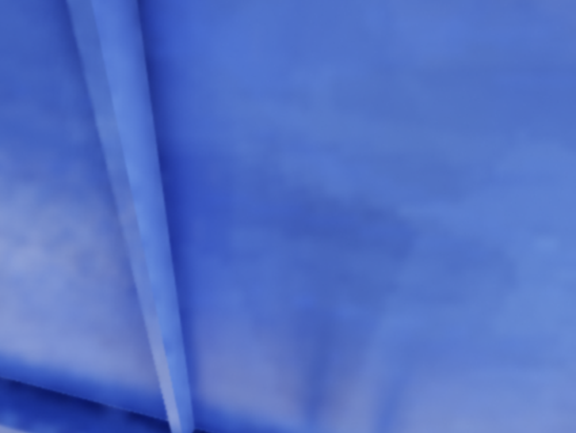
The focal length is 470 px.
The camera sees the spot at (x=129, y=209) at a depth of 7.5 cm.
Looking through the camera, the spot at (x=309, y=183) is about 7.3 cm away.
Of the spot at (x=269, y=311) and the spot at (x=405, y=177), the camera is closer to the spot at (x=405, y=177).
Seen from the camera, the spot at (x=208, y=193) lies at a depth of 8.0 cm.
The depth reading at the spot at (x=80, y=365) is 12.9 cm.
